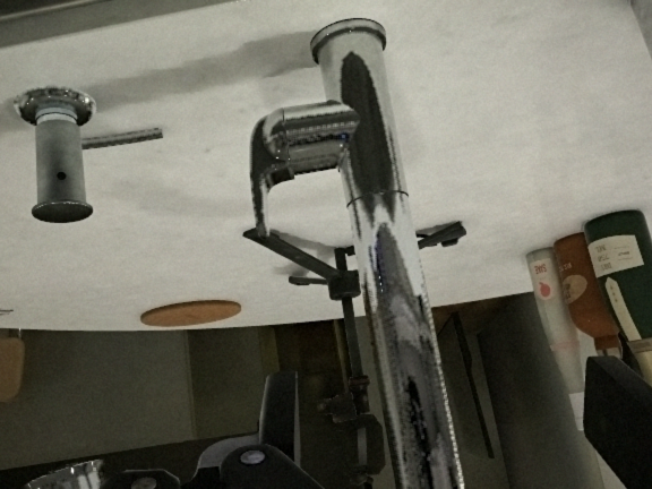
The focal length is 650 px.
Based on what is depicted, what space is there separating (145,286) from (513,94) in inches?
24.88

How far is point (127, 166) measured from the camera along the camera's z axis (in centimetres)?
55.8

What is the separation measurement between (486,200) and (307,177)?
10.96 inches

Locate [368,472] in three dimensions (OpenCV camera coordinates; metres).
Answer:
(0.053, 0.287, 0.816)

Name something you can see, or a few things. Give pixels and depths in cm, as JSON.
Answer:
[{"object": "black tripod stand", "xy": [368, 452], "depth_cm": 82.4}, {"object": "green champagne bottle", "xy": [627, 266], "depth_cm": 93.6}, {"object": "grey soap dispenser", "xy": [52, 157], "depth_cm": 41.8}, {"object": "brown round coaster", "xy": [222, 311], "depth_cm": 119.0}, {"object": "chrome faucet", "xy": [380, 238], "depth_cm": 37.3}, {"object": "faucet handle", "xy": [269, 143], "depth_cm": 39.5}]

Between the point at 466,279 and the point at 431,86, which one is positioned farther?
the point at 466,279

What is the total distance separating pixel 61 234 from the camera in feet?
2.279

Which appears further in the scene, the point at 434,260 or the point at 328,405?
the point at 434,260

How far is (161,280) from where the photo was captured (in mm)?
943

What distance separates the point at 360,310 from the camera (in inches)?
58.24

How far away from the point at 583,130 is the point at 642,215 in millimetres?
394

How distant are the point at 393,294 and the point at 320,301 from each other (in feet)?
3.079

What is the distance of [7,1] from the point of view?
1.248 ft

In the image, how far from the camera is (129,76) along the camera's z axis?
0.426 meters

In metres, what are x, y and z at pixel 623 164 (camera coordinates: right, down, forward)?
(0.347, -0.093, 0.762)

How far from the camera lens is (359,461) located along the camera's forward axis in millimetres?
820

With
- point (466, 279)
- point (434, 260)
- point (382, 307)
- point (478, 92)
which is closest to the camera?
point (382, 307)

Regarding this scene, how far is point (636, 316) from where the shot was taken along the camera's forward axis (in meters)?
0.928
